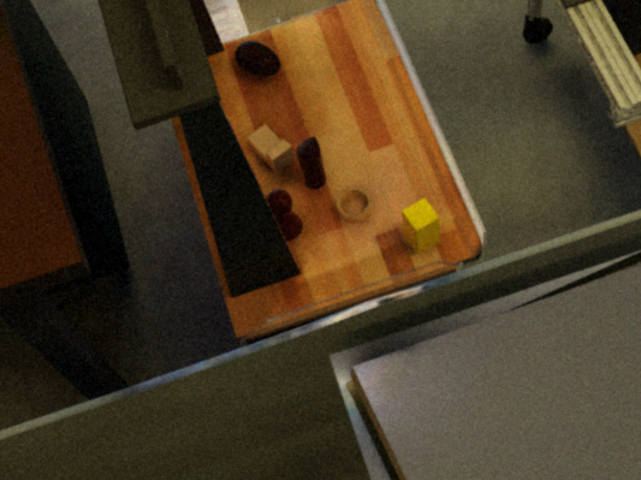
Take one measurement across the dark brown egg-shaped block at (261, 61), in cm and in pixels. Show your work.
Actual size ≈ 5.8 cm
Endpoints: (236, 49), (278, 70)
Size in pixels = sqrt((278 - 236)^2 + (70 - 49)^2) = 47 px
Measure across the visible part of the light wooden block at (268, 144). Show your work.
Actual size ≈ 5.9 cm
Endpoints: (256, 131), (288, 165)
Size in pixels = sqrt((288 - 256)^2 + (165 - 131)^2) = 47 px
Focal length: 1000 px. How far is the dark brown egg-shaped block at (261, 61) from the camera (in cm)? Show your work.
Distance from the camera = focal length * actual size / size in pixels = 1000 * 5.8 / 47 = 123.4 cm
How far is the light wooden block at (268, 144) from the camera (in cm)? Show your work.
Distance from the camera = focal length * actual size / size in pixels = 1000 * 5.9 / 47 = 125.5 cm
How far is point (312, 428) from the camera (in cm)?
135.5
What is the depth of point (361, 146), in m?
1.189
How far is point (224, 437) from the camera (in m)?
1.235
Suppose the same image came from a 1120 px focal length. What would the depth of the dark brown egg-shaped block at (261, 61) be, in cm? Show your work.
Distance from the camera = focal length * actual size / size in pixels = 1120 * 5.8 / 47 = 138.2 cm
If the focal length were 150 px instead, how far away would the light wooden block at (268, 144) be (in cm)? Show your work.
Distance from the camera = focal length * actual size / size in pixels = 150 * 5.9 / 47 = 18.8 cm
